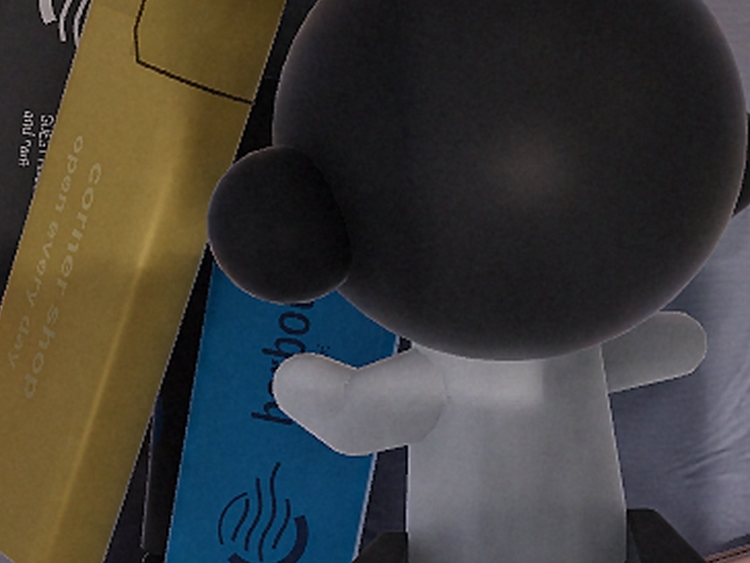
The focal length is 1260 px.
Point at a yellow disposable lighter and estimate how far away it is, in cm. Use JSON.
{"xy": [172, 69], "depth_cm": 14.2}
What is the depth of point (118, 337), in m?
0.147
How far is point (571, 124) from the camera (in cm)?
9.3
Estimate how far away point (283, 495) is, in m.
0.161
